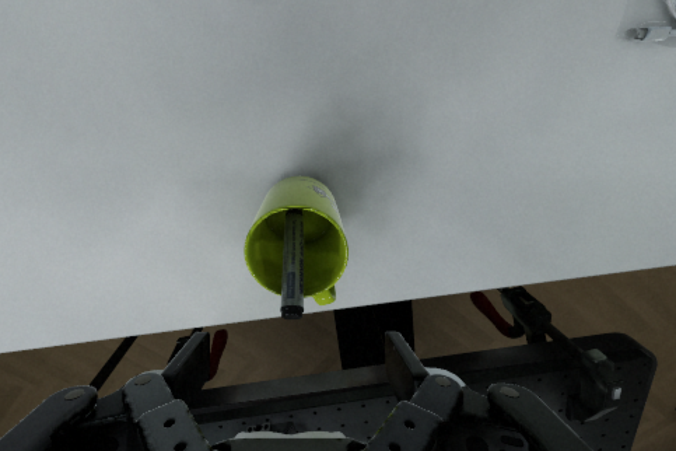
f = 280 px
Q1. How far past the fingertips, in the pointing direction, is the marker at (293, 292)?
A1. 7.2 centimeters

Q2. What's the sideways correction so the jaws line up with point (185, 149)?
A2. left by 12.2 centimeters

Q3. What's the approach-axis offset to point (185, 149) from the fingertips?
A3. 14.0 centimeters

